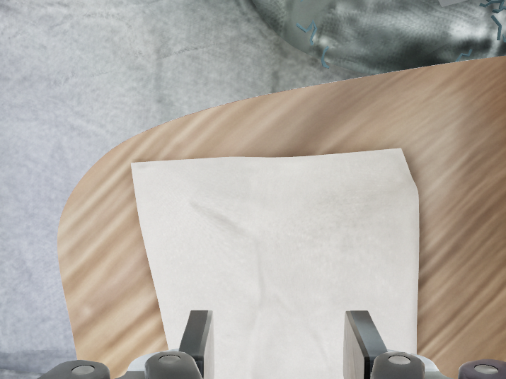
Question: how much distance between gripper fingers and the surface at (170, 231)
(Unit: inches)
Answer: 5.7 inches in a straight line.

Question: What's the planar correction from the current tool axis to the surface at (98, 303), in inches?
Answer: Move 3.4 inches to the left and 1.2 inches down.

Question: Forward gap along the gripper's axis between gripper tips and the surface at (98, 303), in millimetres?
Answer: Roughly 128 millimetres.

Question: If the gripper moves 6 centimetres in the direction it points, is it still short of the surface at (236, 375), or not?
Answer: Yes.

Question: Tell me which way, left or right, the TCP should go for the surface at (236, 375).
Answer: The surface at (236, 375)? left.

